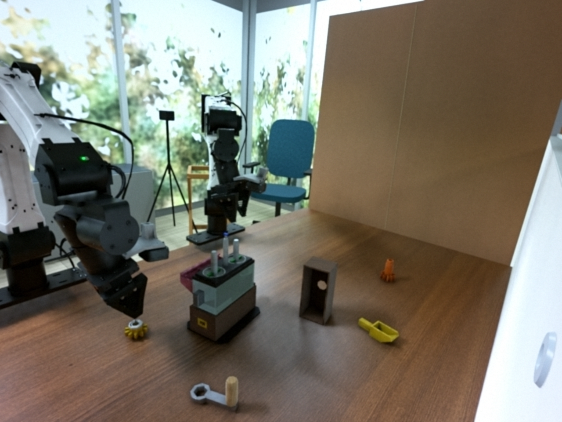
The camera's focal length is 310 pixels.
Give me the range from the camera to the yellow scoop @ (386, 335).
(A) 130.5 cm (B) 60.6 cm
(B)
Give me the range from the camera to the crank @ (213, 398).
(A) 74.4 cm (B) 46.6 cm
(B)
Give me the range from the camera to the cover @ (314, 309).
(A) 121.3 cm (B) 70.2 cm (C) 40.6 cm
(B)
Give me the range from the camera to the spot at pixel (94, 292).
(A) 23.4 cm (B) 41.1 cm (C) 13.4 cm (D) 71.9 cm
(D)
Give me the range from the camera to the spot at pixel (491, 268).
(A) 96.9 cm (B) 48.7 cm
(A)
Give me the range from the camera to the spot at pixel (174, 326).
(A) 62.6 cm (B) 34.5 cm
(A)
